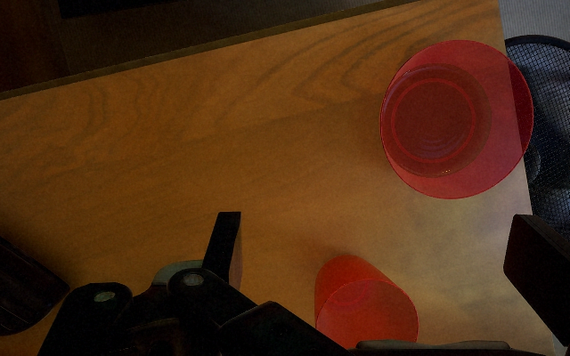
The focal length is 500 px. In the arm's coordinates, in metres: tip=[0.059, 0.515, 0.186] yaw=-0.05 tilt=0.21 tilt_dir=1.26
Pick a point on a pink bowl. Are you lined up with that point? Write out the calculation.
Pink bowl: pixel (479, 127)
Spot straight below the gripper: (298, 150)
Offset right in the picture ≈ 0.154 m
Offset up in the picture ≈ 0.021 m
Picture right, in the arm's axes = (cos(yaw), sin(yaw)) = (cos(-0.05), sin(-0.05)) = (0.999, -0.050)
Picture up, in the arm's axes = (-sin(yaw), cos(yaw)) = (0.050, 0.999)
Move = offset right × picture right + offset up × picture up = 0.154 × (0.999, -0.050) + 0.021 × (0.050, 0.999) = (0.155, 0.013) m
New position = tip + move = (0.059, 0.515) + (0.155, 0.013) = (0.214, 0.528) m
Distance to move = √(0.155² + 0.013²) = 0.156 m
Lined up (within 0.02 m)? 0.156 ≥ 0.02, so no
